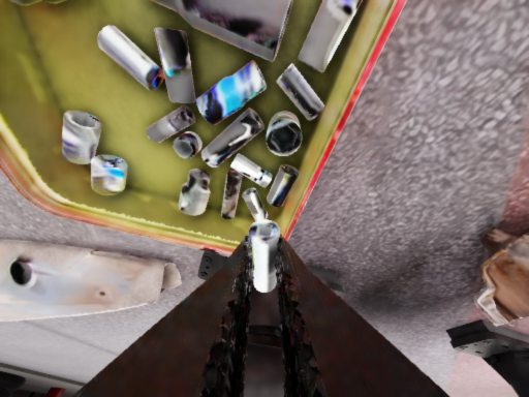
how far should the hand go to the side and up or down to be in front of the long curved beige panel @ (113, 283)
229 mm left, 174 mm down

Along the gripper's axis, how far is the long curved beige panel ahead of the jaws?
95 mm

